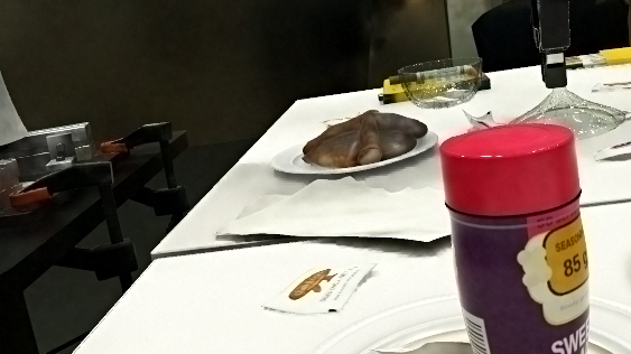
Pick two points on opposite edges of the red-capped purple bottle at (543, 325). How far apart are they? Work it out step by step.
True size ≈ 4.5 cm
Endpoints: (467, 333), (589, 321)
Size in pixels = √((589 − 467)² + (333 − 321)²) = 123 px
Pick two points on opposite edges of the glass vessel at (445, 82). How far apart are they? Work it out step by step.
True size ≈ 11.3 cm
Endpoints: (402, 89), (481, 78)
Size in pixels = √((481 − 402)² + (89 − 78)²) = 80 px
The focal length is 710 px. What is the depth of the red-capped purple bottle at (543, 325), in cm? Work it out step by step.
Depth = focal length × true size ÷ size in pixels = 710 × 4.5 ÷ 123 = 26.0 cm
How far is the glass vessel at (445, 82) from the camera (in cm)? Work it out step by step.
Depth = focal length × true size ÷ size in pixels = 710 × 11.3 ÷ 80 = 100.3 cm
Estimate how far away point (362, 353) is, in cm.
35.8
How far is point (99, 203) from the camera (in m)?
0.779
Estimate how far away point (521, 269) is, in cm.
24.9
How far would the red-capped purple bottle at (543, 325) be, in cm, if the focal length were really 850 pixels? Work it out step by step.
Depth = focal length × true size ÷ size in pixels = 850 × 4.5 ÷ 123 = 31.1 cm
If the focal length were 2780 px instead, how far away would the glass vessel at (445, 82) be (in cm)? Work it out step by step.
Depth = focal length × true size ÷ size in pixels = 2780 × 11.3 ÷ 80 = 392.7 cm
